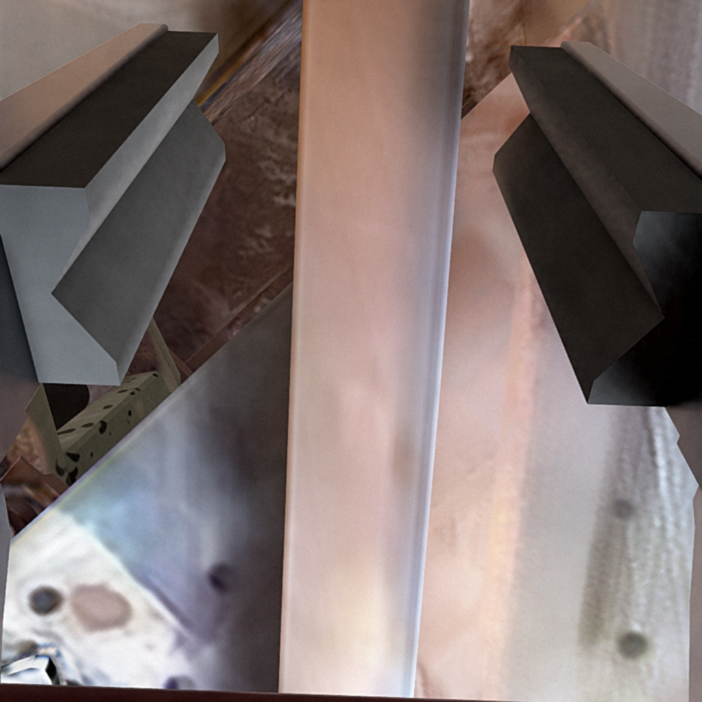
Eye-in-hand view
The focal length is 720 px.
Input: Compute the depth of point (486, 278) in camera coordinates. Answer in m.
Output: 0.169 metres
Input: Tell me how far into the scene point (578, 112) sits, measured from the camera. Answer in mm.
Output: 78 millimetres
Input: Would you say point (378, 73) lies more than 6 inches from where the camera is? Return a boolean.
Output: false
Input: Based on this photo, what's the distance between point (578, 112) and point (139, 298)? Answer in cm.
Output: 5.1 centimetres
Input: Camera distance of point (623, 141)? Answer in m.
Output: 0.070 metres
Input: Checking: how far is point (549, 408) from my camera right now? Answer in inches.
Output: 6.9 inches
